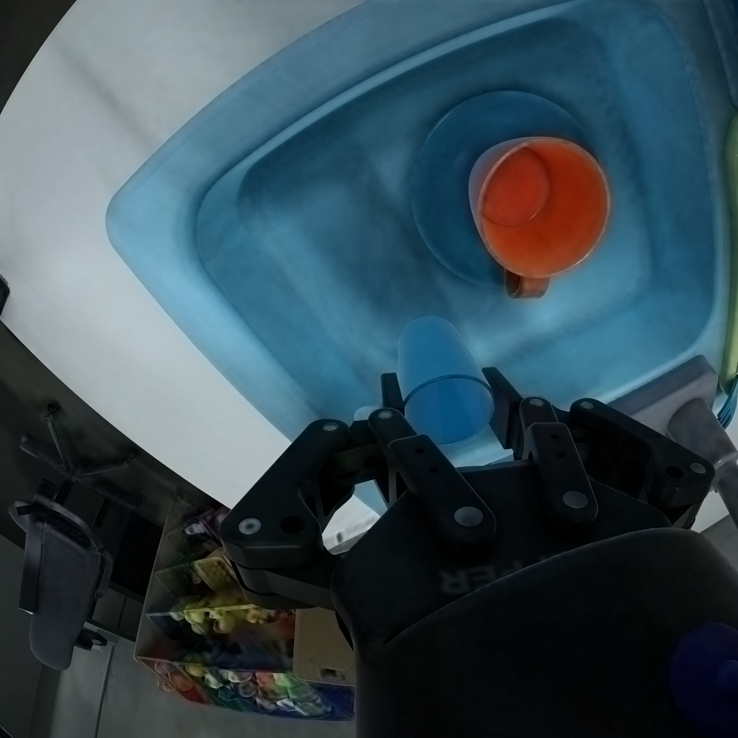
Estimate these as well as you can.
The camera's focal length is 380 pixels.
distance from camera to the orange cup located at column 558, row 217? 15.3 centimeters
Distance, the chair located at column 50, row 599 to the orange cup located at column 558, row 217? 168.1 centimeters
Please verify whether the lens is less than 16 centimeters from pixel column 26, row 304. Answer yes or no. no
Please determine whether pixel column 715, row 293 is closer to the camera than the chair located at column 50, row 599. Answer yes or no. yes
ok so pixel column 208, row 274 and pixel column 546, row 459, which one is further away from the camera in this shot pixel column 208, row 274
What's the distance to pixel column 441, row 131 from the camera position? 14.0 centimeters
